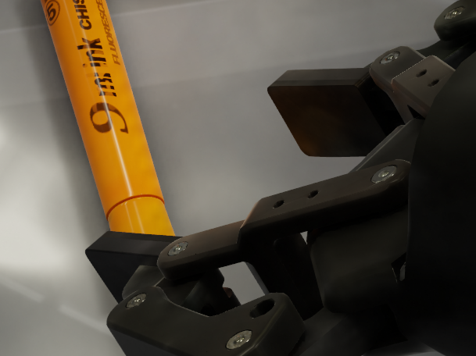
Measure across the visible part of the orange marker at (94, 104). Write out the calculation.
Real span ≈ 1.7 cm
Edge pixels: (74, 111), (132, 93)
Span in pixels = √((132 − 74)² + (111 − 93)²) = 61 px
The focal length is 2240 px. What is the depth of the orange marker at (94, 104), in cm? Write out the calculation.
Depth = focal length × real span ÷ span in pixels = 2240 × 1.7 ÷ 61 = 62.4 cm
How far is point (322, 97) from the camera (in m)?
0.548
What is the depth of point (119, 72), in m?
0.634
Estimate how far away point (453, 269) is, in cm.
42.3
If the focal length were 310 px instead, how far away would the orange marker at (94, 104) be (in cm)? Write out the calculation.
Depth = focal length × real span ÷ span in pixels = 310 × 1.7 ÷ 61 = 8.6 cm
